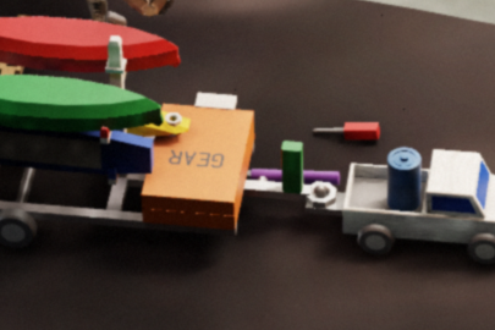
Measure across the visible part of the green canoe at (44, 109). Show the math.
Physical size ~ 5.4 cm
Edge pixels: (43, 130), (48, 77)
Size in the image = sqrt((48 - 43)**2 + (130 - 77)**2) = 53 px
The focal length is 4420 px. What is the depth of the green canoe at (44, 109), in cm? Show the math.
Distance from the camera = focal length * physical size / size in the image = 4420 * 5.4 / 53 = 450.3 cm
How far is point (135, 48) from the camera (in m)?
4.347
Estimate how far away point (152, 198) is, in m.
4.335
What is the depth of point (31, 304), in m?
4.331
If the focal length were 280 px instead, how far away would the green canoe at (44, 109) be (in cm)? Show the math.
Distance from the camera = focal length * physical size / size in the image = 280 * 5.4 / 53 = 28.5 cm
